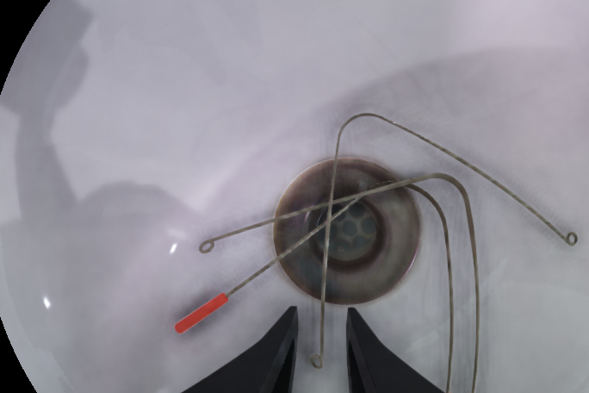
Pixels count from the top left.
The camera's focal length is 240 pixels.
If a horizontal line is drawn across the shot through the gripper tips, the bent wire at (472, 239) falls above it.
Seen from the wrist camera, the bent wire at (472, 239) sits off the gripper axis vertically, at 3.6 centimetres up.
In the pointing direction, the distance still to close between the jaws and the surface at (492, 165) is 2.5 centimetres.
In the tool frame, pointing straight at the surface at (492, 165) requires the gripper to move up.
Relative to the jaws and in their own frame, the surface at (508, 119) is 8.8 centimetres right, 9.2 centimetres up and 1.6 centimetres forward.
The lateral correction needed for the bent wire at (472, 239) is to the right.
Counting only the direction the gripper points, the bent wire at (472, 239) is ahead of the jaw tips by 0.5 centimetres.
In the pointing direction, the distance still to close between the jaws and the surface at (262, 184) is 3.4 centimetres.
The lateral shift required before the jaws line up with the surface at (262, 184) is 3.1 centimetres left.
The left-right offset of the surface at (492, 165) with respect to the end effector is 8.8 centimetres right.
